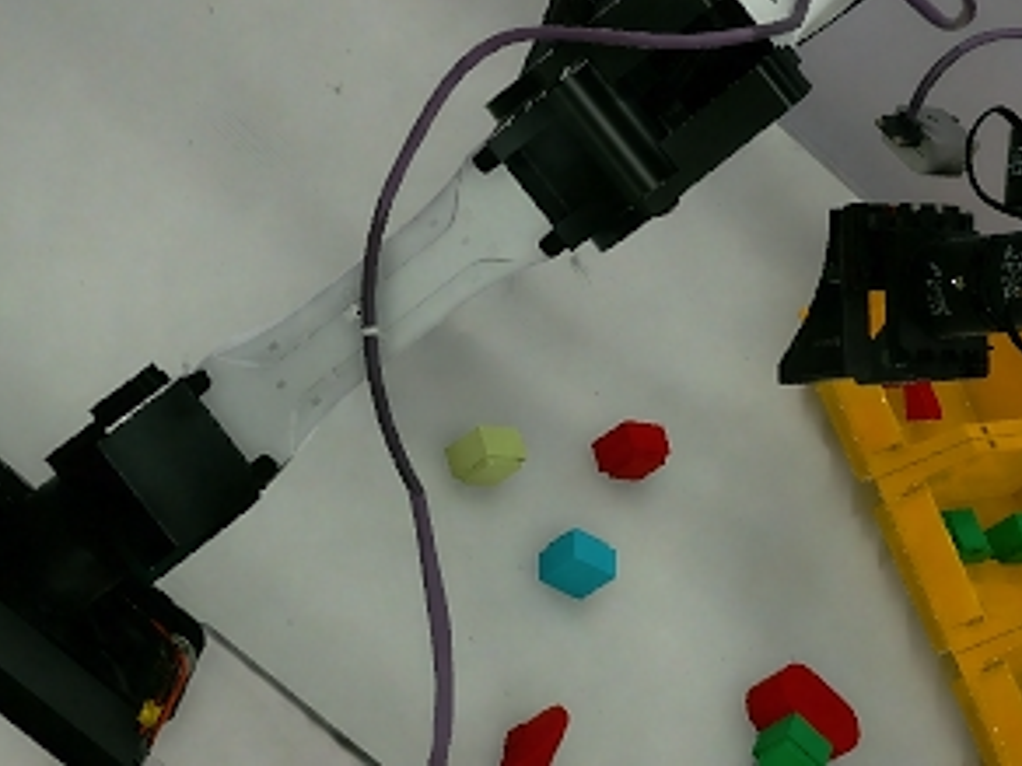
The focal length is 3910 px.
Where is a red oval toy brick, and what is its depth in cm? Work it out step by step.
Location: (838, 718)
Endpoints: (752, 685), (860, 732)
Apparent size = √((860 − 752)² + (732 − 685)²) = 118 px
Real size ≈ 7.0 cm
Depth = focal length × real size / apparent size = 3910 × 7.0 / 118 = 231.9 cm
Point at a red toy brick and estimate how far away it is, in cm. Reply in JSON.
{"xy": [547, 732], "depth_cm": 213.8}
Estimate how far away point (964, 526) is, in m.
2.50
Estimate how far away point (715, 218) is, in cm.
253.8
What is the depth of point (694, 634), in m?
2.31
